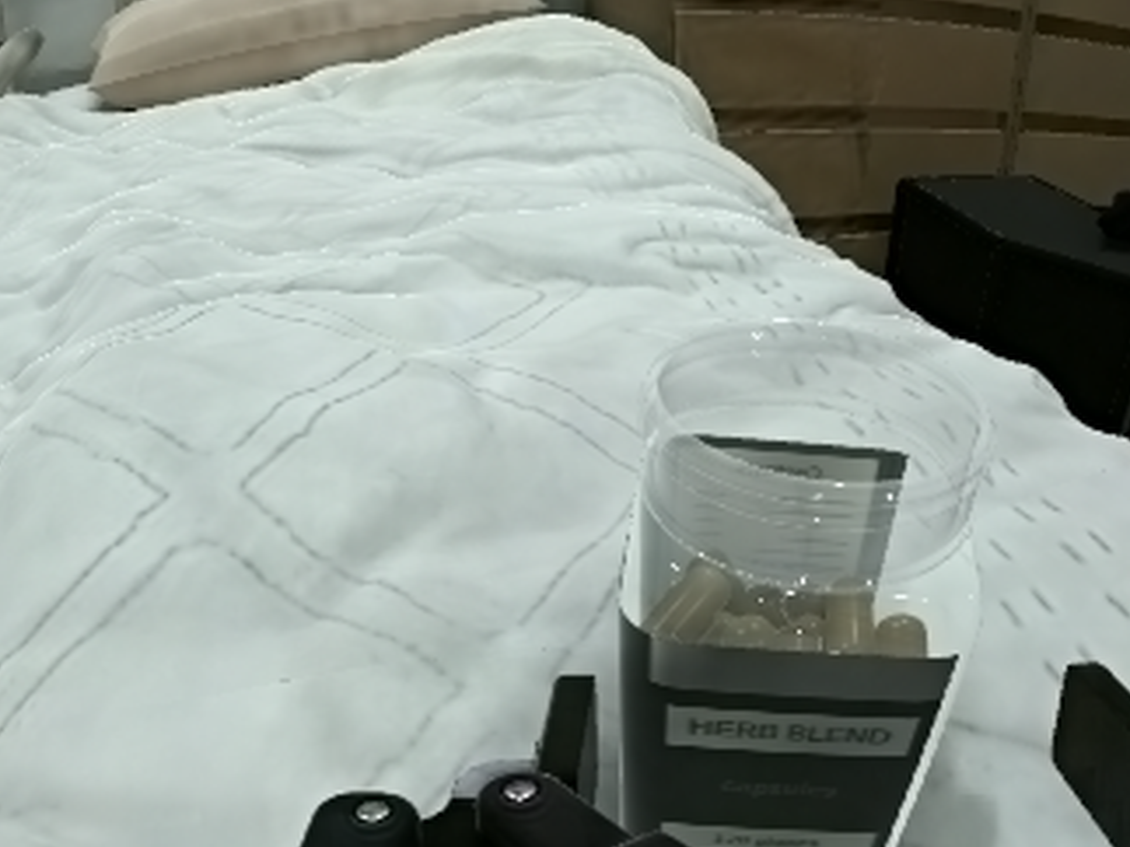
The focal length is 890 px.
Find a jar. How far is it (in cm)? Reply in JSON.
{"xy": [837, 432], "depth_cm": 19.7}
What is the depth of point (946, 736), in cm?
22.4
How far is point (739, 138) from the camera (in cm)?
156.5
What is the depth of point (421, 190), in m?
0.518
